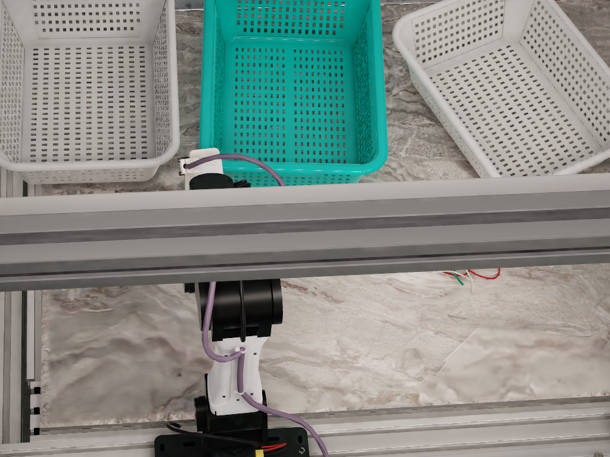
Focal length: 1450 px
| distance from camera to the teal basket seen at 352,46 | 7.5 feet. |
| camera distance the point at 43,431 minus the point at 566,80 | -1.0 feet. |
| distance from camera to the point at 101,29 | 7.3 feet. |
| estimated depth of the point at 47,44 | 7.4 feet. |
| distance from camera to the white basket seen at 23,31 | 7.3 feet. |
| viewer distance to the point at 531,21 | 7.4 feet. |
